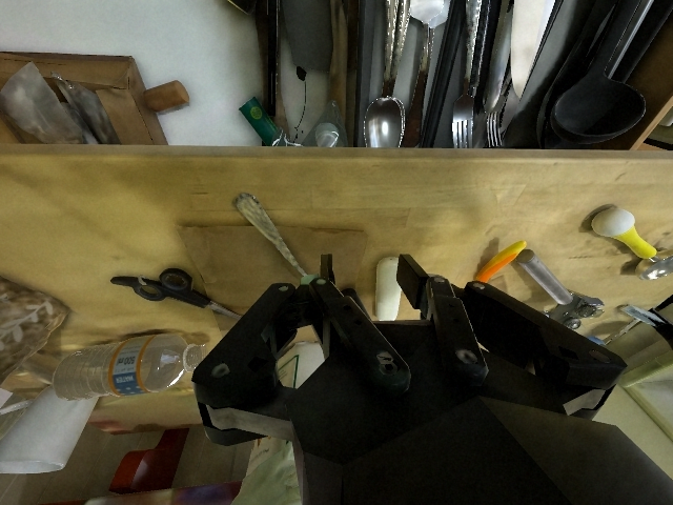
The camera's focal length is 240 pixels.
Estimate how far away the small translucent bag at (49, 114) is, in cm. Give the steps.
True span ≈ 5.0 cm
Opposite edges: (29, 132), (63, 102)
Span in the image = √((63 - 29)² + (132 - 102)²) = 45 px
Distance = focal length × true span / span in the image = 240 × 5.0 / 45 = 26.7 cm
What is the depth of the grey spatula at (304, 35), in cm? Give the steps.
True span ≈ 5.1 cm
Opposite edges: (288, 37), (332, 34)
Span in the image = √((332 - 288)² + (37 - 34)²) = 44 px
Distance = focal length × true span / span in the image = 240 × 5.1 / 44 = 27.8 cm
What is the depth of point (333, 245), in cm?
23.7
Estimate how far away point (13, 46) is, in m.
0.26
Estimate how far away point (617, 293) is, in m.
0.35
